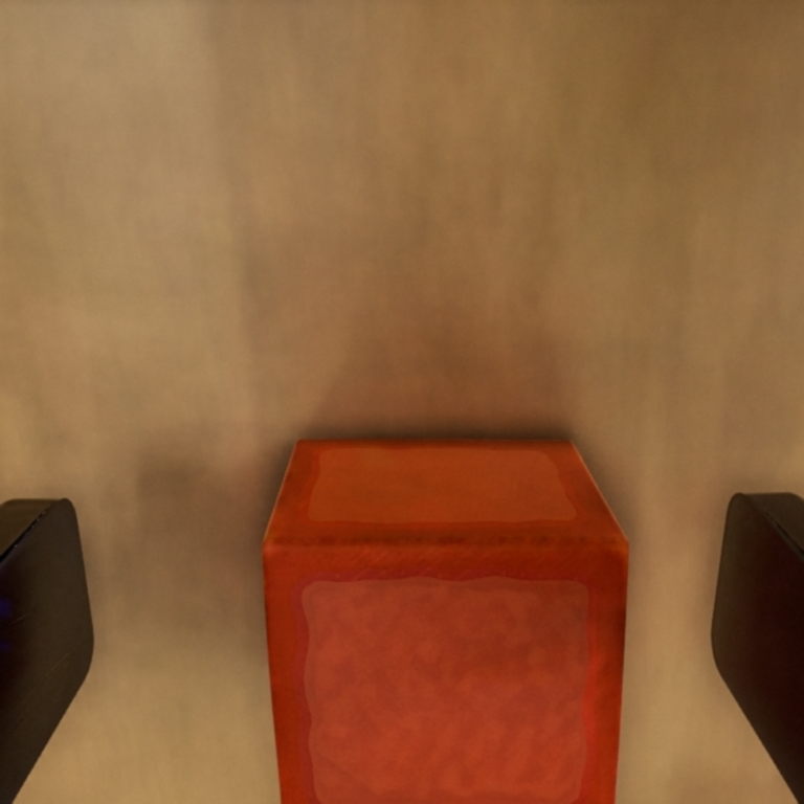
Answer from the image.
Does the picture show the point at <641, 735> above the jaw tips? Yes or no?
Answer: No
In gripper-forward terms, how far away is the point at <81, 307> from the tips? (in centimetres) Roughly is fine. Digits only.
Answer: 1
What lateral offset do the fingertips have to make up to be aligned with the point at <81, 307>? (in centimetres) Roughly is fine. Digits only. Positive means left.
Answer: 4
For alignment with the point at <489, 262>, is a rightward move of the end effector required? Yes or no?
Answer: Yes
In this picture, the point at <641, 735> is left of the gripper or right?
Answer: right
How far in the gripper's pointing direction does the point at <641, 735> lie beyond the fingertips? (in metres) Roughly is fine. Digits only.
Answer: 0.01
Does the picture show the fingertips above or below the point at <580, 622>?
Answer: Above
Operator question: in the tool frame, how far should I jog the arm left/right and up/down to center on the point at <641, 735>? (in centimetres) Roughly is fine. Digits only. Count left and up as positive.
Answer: -4, -4
